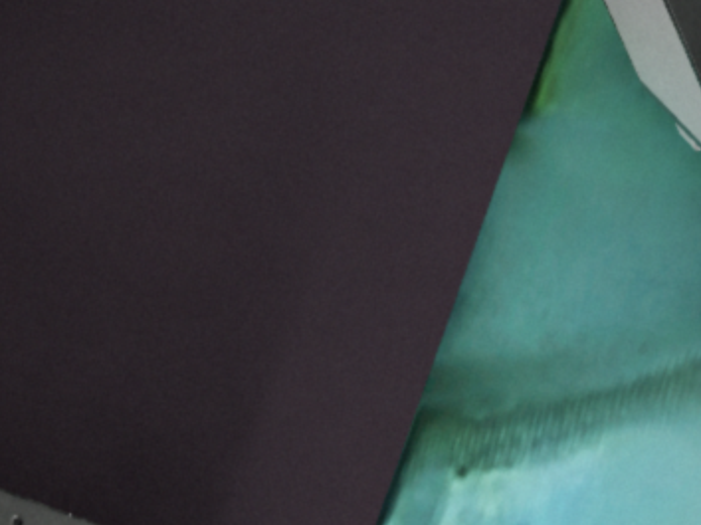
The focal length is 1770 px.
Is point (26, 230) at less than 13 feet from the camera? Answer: yes
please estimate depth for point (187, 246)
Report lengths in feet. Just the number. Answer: 5.3
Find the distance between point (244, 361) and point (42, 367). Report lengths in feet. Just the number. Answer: 0.6
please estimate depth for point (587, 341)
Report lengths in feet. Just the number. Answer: 2.3
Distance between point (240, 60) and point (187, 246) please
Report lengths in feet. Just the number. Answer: 0.6
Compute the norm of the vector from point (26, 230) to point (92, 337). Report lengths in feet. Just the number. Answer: 0.4
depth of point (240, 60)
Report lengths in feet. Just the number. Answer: 5.5
